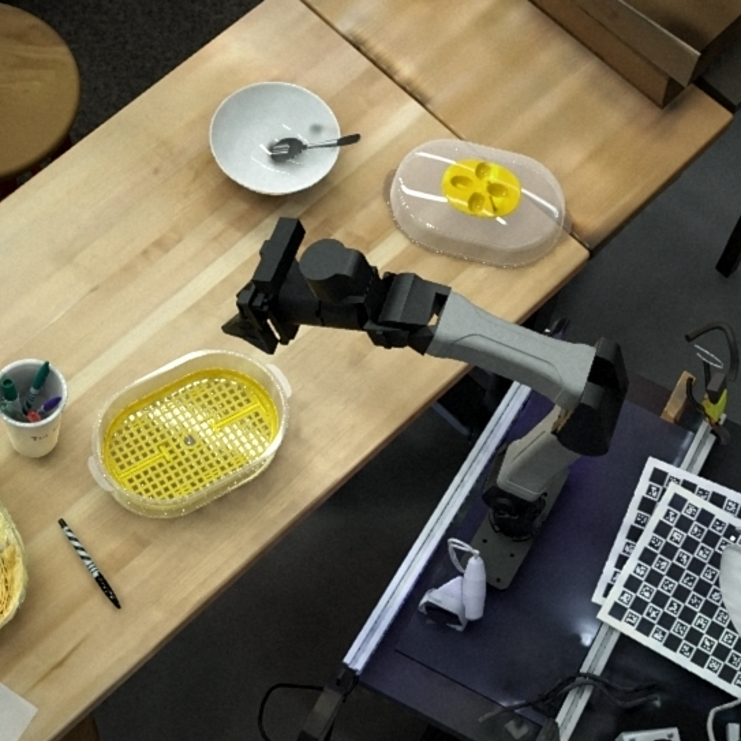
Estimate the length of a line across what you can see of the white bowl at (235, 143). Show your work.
True size ~ 17.4 cm
Opposite edges: (217, 108), (332, 166)
Size in pixels = sqrt((332 - 217)**2 + (166 - 108)**2) = 129 px
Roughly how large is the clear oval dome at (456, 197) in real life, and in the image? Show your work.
True size ~ 26.0 cm
Opposite edges: (384, 181), (571, 225)
Size in pixels = sqrt((571 - 384)**2 + (225 - 181)**2) = 192 px
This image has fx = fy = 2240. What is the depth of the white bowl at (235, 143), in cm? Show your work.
Distance from the camera = focal length * true size / size in pixels = 2240 * 17.4 / 129 = 302.1 cm
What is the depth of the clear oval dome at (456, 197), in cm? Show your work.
Distance from the camera = focal length * true size / size in pixels = 2240 * 26.0 / 192 = 303.3 cm
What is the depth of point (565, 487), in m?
2.98
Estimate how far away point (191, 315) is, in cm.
292.6
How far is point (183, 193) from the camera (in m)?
3.00
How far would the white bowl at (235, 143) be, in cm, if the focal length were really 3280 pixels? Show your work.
Distance from the camera = focal length * true size / size in pixels = 3280 * 17.4 / 129 = 442.4 cm
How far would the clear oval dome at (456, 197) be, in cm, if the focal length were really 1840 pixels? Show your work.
Distance from the camera = focal length * true size / size in pixels = 1840 * 26.0 / 192 = 249.2 cm
